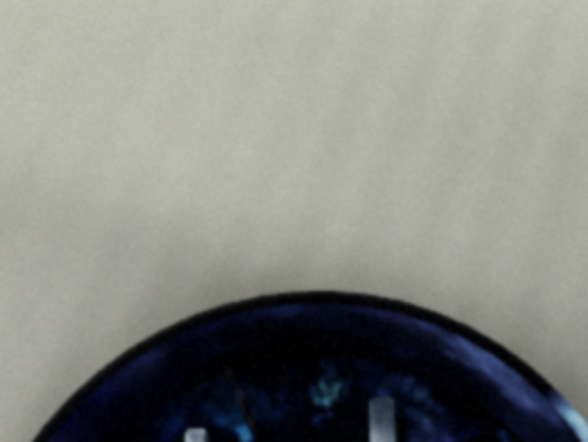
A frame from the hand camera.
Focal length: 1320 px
How far does the camera sit from pixel (456, 303)? In centimeters, please. Number only. 13.5
What's the depth of pixel (95, 334) in this frame? In centimeters, please. Number only. 13.6
pixel (181, 301) further than 20 cm from cam
(Y/N) N
